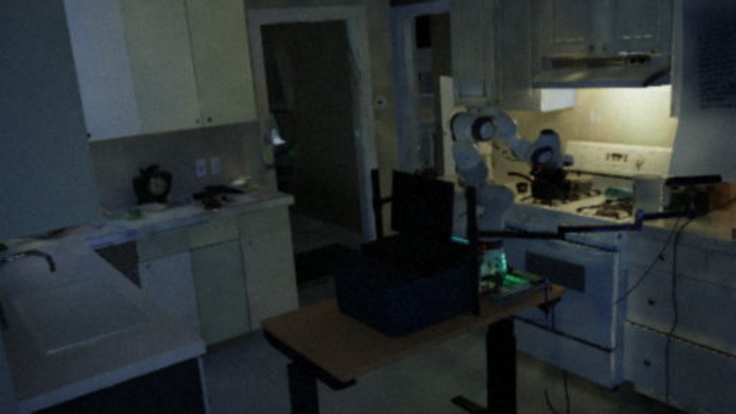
From the spot at pixel (298,413) to the tub seen at (403,299) it is 0.58 metres.
In camera coordinates, the tub seen at (403,299) has a depth of 2.38 metres.
Seen from the camera, the spot at pixel (716,373) lies at a depth of 2.89 metres.
Measured point to point, the spot at pixel (526,337) and the spot at pixel (716,373) are 1.05 metres apart.
Measured in 3D, the distance from the spot at pixel (580,263) to the spot at pixel (702,132) is 0.83 metres.
From the camera, the spot at pixel (526,337) is more distant than the spot at pixel (298,413) by 1.29 metres.
Depth comparison of the spot at pixel (702,132) and the spot at pixel (431,387): the farther is the spot at pixel (431,387).
